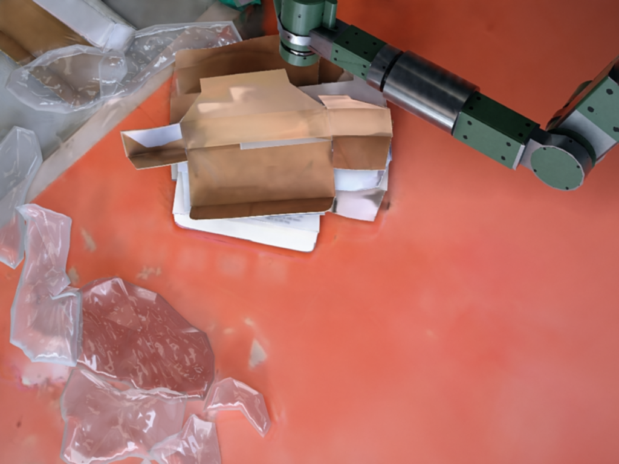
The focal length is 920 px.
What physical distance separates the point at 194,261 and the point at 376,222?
0.284 m

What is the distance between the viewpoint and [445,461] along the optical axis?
1317 millimetres

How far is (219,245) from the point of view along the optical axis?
4.497ft

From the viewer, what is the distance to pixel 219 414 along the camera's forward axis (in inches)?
54.65

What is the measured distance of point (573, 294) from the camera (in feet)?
4.143

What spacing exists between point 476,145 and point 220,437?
0.653 m

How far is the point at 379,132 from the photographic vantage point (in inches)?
49.95

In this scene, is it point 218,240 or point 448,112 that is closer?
point 448,112

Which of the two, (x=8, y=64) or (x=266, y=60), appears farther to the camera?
(x=8, y=64)

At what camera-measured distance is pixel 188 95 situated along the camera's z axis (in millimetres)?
1347

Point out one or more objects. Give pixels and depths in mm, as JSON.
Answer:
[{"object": "clear plastic wrap", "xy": [43, 78], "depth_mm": 1380}, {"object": "brown cardboard box", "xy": [219, 116], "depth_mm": 1305}, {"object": "clear plastic scrap", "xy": [233, 398], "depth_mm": 1356}]

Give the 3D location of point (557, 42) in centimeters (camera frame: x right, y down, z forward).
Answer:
(33.8, -25.8, 124.6)

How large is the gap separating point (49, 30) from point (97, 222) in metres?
0.304

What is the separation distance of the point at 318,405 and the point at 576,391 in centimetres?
36.8

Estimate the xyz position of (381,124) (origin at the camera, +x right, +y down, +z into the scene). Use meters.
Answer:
(0.100, -0.148, 1.264)

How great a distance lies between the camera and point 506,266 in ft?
4.200

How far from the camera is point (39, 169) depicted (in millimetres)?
1428

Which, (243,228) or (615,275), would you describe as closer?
(615,275)
